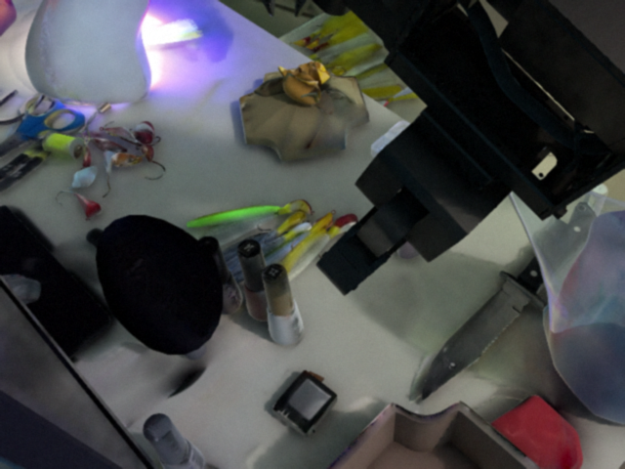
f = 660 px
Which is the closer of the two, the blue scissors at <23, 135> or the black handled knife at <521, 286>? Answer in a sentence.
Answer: Comparing the blue scissors at <23, 135> with the black handled knife at <521, 286>, the nearer to the camera is the black handled knife.
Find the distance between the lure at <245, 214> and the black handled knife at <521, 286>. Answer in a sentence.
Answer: A straight line from the lure at <245, 214> to the black handled knife at <521, 286> would be 257 mm long.
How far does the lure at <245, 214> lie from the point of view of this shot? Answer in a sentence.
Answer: Measured from the camera, the lure at <245, 214> is 621 mm away.
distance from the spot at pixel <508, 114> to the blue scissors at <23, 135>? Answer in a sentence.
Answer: A straight line from the spot at pixel <508, 114> to the blue scissors at <23, 135> would be 587 mm long.
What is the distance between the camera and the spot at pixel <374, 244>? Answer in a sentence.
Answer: The distance from the camera to the spot at pixel <374, 244> is 345 mm.
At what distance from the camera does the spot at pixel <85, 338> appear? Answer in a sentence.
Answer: The spot at pixel <85, 338> sits 554 mm from the camera.
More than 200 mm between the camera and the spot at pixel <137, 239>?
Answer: Yep
